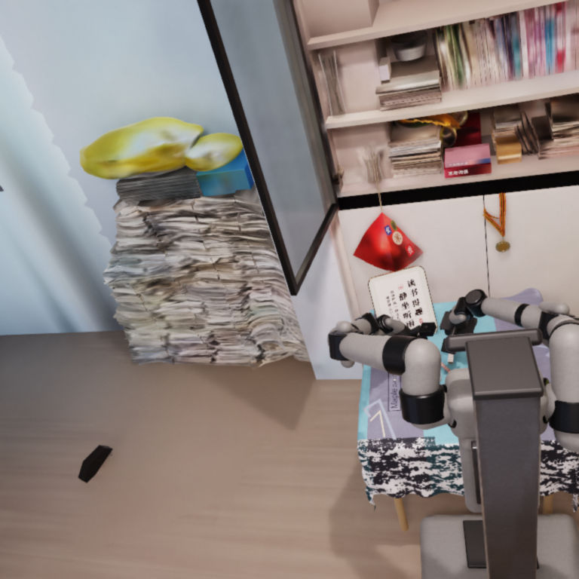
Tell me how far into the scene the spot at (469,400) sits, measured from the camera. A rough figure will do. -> Approximately 1.2 m.
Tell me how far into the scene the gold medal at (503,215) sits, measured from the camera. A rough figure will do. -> Approximately 2.0 m.
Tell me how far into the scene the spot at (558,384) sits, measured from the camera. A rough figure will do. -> Approximately 1.2 m.
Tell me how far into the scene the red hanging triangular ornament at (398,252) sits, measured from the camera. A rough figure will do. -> Approximately 2.2 m.
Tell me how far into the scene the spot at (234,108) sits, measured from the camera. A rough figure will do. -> Approximately 1.5 m.
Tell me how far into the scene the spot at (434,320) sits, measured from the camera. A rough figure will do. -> Approximately 2.0 m.
